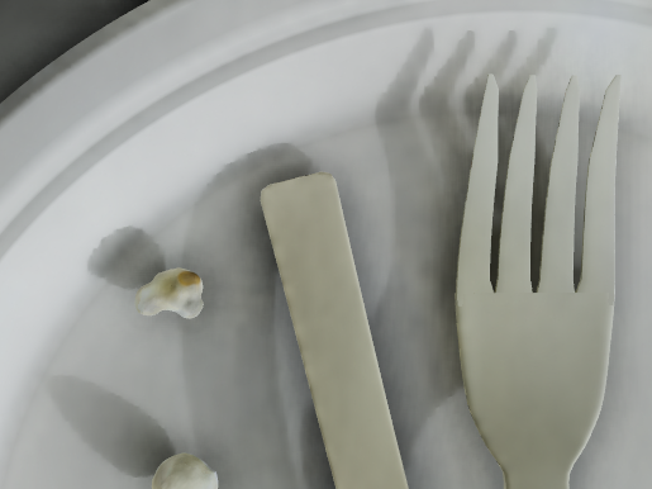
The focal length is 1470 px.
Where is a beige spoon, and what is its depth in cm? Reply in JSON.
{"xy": [327, 351], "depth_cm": 22.7}
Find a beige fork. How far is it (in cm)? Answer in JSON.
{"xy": [526, 426], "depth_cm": 23.3}
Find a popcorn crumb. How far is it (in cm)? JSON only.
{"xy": [166, 290], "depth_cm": 22.7}
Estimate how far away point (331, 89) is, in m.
0.224
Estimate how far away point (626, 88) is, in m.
0.226
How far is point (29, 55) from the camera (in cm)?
22.8
